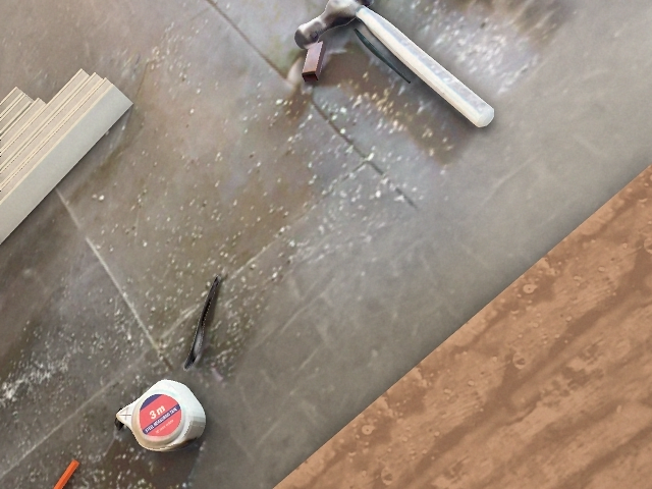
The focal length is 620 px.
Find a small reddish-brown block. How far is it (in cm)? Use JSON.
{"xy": [318, 49], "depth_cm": 67.4}
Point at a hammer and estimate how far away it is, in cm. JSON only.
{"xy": [345, 9], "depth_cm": 66.6}
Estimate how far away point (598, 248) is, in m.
0.517
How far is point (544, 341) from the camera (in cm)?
50.4
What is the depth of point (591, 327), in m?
0.498
